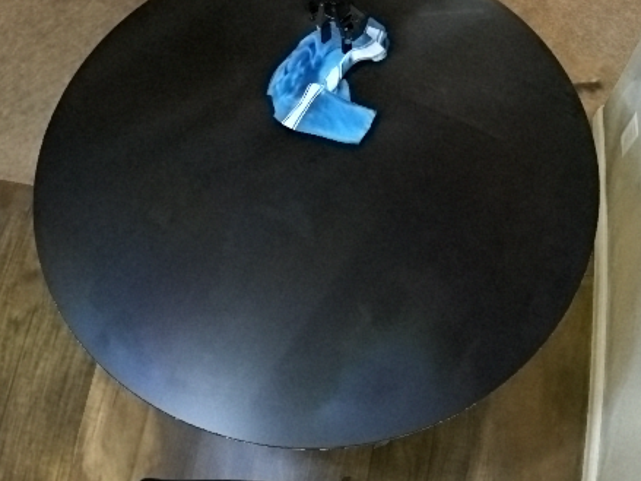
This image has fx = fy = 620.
Give the depth of the spot at 25,452 relative to the camera. (Unit: meters) Tell me briefly. 1.63 m from the camera.
Give the depth of the spot at 2,392 relative to the camera. (Unit: meters) Tell me briefly. 1.70 m from the camera.
Give the depth of the spot at 435,243 relative to the camera. (Unit: meters) Tell me briefly. 1.01 m from the camera.
Give the depth of the spot at 557,395 relative to the camera. (Unit: meters) Tell me briefly. 1.63 m from the camera.
Give the depth of the spot at 411,458 relative to the camera. (Unit: meters) Tell me briefly. 1.59 m from the camera.
Give the depth of the spot at 283,163 relative to the camera. (Unit: meters) Tell me briefly. 1.09 m from the camera.
What is the depth value of the spot at 349,211, in meters? Tell me briefly. 1.04 m from the camera.
